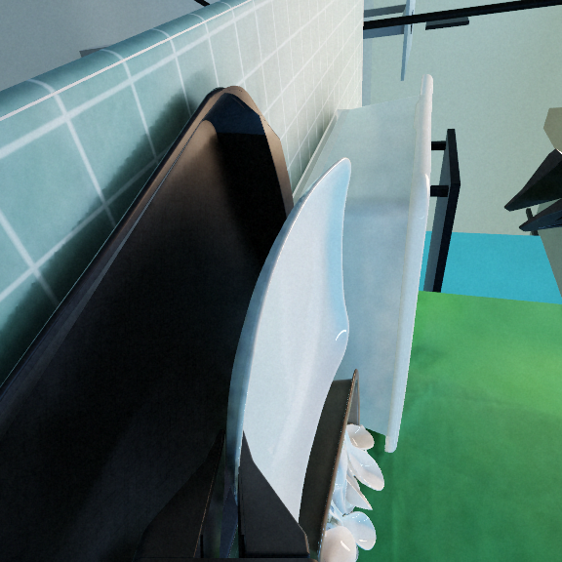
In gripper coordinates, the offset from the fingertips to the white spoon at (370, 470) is 17.6 cm to the right, 22.9 cm down and 31.3 cm forward.
